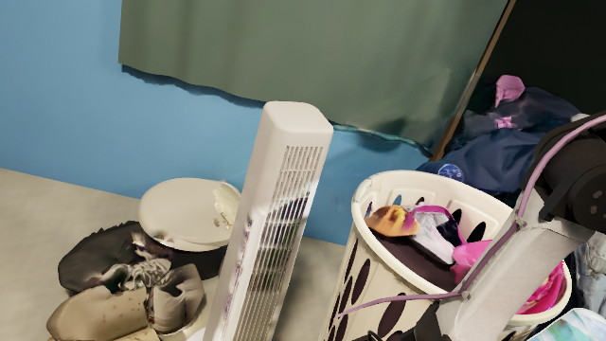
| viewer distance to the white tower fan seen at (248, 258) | 38.4 inches. |
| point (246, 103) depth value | 60.5 inches. |
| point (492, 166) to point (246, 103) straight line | 30.6 inches. |
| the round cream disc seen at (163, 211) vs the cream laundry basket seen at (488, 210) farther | The round cream disc. |
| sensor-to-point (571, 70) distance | 55.3 inches. |
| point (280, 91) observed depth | 57.8 inches. |
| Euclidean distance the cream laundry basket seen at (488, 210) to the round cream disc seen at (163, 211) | 35.7 inches. |
